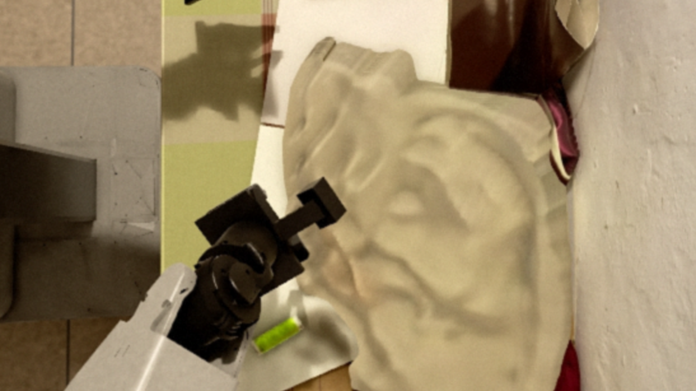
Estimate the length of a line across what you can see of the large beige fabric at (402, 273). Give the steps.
True size ~ 37.0 cm
Opposite edges: (296, 282), (572, 260)
Size in the image = sqrt((572 - 296)**2 + (282 - 260)**2) = 277 px
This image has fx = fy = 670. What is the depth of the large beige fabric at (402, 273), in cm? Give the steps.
Distance = focal length * true size / size in the image = 670 * 37.0 / 277 = 89.5 cm
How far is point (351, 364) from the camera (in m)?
0.871
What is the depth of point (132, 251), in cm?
132.7
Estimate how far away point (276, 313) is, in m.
0.881
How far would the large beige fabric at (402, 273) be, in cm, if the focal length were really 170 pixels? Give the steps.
Distance = focal length * true size / size in the image = 170 * 37.0 / 277 = 22.7 cm
